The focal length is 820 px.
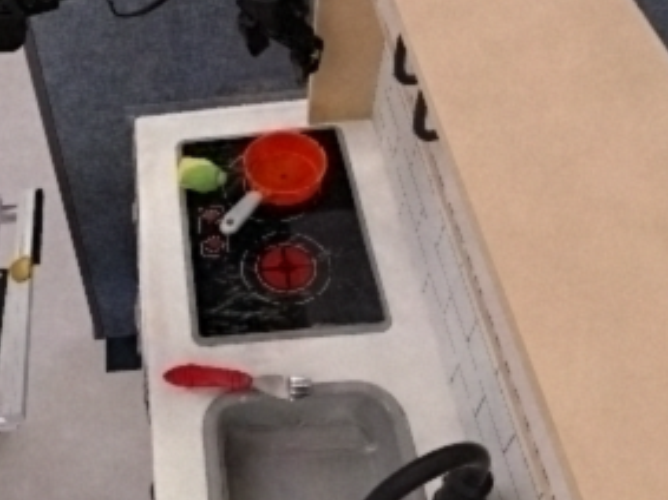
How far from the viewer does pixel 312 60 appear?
31.58 inches

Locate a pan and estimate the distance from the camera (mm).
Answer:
[279,159], 950 mm

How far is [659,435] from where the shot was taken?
1.021 ft

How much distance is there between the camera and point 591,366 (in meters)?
0.324

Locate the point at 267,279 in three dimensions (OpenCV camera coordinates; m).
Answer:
(-0.072, 0.029, 0.852)

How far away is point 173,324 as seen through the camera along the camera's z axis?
81.5cm

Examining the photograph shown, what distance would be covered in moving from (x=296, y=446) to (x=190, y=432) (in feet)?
0.392

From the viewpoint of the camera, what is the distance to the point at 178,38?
3.541 feet

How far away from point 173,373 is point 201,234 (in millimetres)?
175

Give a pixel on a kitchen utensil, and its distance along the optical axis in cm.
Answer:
[279, 387], 77.8 cm

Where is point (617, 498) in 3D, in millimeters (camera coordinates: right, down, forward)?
(86, 79, 296)

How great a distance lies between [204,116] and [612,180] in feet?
2.237

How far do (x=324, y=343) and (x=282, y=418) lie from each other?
8.5 centimetres

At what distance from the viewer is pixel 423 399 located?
79.5 centimetres

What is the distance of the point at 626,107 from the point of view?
40.7cm

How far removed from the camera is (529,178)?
377 millimetres
